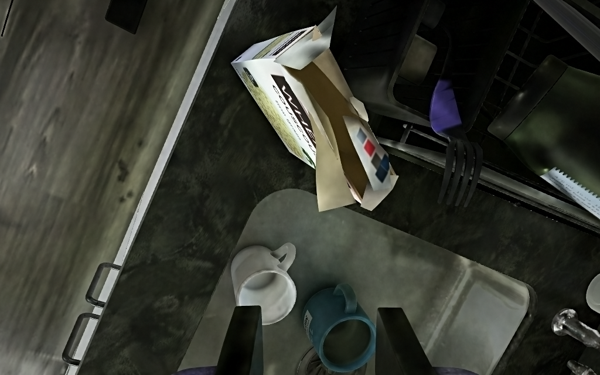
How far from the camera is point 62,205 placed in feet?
3.662

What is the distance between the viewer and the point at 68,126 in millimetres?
1074

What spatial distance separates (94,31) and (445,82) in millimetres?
1028

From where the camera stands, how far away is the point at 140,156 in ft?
3.735

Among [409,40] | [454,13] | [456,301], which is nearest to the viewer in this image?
[409,40]

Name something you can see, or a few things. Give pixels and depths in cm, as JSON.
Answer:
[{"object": "fork", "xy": [446, 122], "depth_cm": 24.9}, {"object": "blue mug", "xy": [336, 334], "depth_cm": 62.0}, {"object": "white mug", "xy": [260, 285], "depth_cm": 57.8}]

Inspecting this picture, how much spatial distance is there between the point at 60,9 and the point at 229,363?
1.170 meters

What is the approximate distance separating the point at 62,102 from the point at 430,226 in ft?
3.230

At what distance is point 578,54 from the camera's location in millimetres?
328

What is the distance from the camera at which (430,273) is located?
0.657 m

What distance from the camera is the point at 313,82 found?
0.886 feet

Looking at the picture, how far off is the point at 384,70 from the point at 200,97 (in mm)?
176

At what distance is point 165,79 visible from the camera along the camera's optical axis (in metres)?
1.108

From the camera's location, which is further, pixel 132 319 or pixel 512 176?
pixel 512 176

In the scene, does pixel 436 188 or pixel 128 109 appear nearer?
pixel 436 188

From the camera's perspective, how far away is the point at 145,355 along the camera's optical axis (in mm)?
406

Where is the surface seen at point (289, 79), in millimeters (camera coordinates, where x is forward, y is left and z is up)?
(198, 5, 51)

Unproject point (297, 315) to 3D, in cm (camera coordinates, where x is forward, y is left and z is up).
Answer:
(61.5, 0.3, -18.7)
